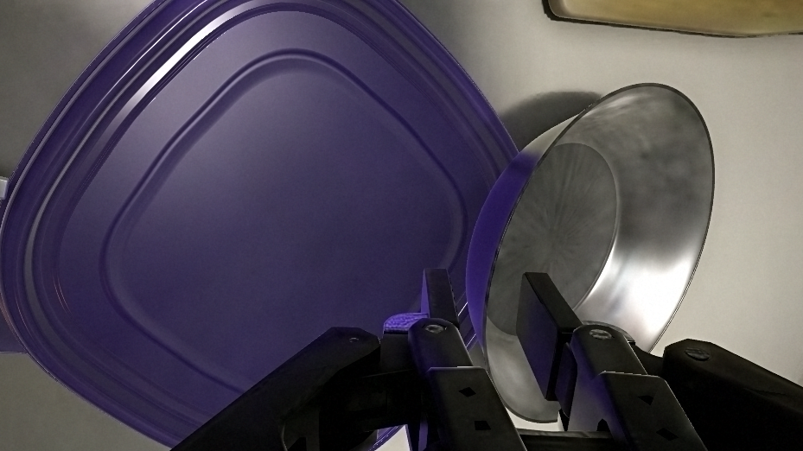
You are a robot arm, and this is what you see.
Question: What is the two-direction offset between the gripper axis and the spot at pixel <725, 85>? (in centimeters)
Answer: Aligning the claw with the spot at pixel <725, 85> in the gripper frame takes 12.4 cm right and 5.6 cm up.

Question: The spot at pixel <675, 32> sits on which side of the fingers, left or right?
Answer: Relative to my fingers, the spot at pixel <675, 32> is on my right.

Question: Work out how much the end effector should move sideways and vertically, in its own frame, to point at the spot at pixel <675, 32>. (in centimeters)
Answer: The sideways and vertical offset from the gripper's axis to the spot at pixel <675, 32> is 9.1 cm right and 7.8 cm up.

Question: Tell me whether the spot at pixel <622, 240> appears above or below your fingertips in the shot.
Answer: In the shot, the spot at pixel <622, 240> is above the fingertips.

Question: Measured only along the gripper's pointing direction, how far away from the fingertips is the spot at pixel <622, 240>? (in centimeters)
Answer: Looking down the gripper's axis, the fingertips are behind the spot at pixel <622, 240> by 8.6 cm.

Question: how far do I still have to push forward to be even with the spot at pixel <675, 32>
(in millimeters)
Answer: Along the gripper's pointing direction, the spot at pixel <675, 32> lies ahead of the fingertips by 100 mm.

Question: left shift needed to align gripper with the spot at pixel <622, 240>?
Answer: no

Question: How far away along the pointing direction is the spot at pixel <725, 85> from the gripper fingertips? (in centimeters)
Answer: Moving straight along its axis, the tool tip reaches the level of the spot at pixel <725, 85> after 11.3 cm.

